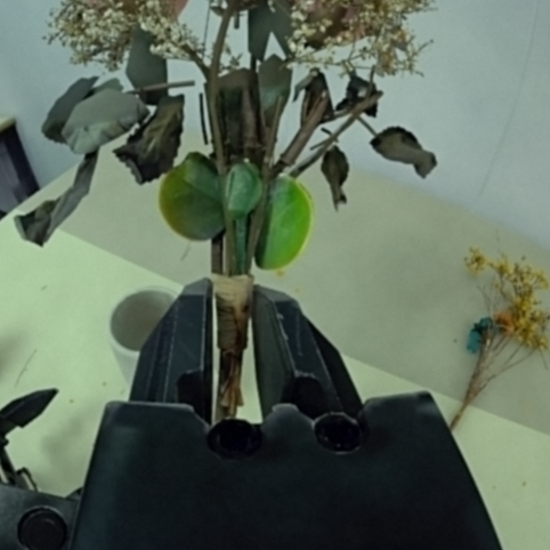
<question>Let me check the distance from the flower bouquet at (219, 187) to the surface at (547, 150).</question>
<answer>24.0 inches</answer>
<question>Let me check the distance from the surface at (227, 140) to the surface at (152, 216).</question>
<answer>16.5 inches</answer>
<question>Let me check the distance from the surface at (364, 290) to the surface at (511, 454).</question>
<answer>10.7 inches</answer>
